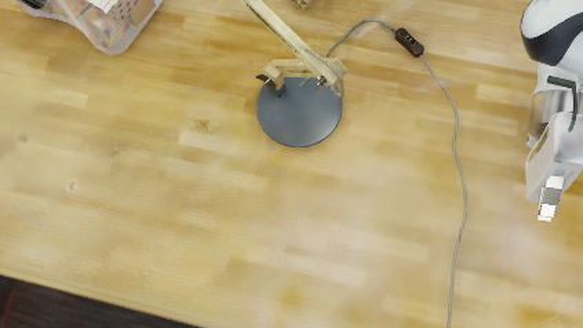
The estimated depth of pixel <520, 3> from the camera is 1.44 m.
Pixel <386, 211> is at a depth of 1.34 m.
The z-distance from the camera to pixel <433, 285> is 1.31 m.
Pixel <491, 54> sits 1.41 m from the camera.
